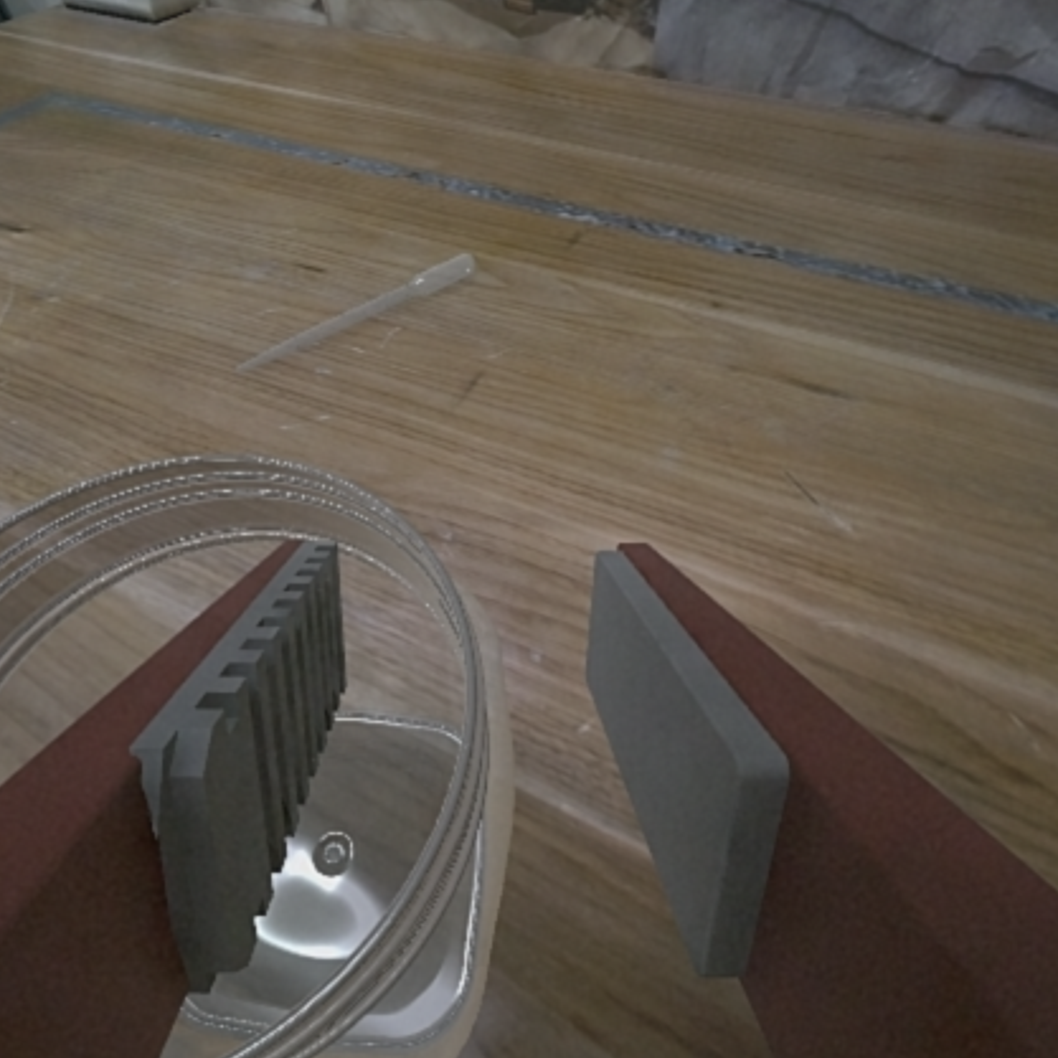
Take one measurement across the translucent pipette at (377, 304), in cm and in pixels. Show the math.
True span ≈ 15.1 cm
Endpoints: (236, 369), (474, 261)
Span in the image = √((474 − 236)² + (369 − 261)²) = 261 px
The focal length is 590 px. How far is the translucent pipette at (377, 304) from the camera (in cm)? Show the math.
Distance = focal length × true span / span in the image = 590 × 15.1 / 261 = 34.1 cm
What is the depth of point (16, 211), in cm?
40.2
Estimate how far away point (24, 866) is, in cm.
2.7
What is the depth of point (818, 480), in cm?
26.3
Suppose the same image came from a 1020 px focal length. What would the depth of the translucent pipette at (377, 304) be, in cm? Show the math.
Distance = focal length × true span / span in the image = 1020 × 15.1 / 261 = 59.0 cm
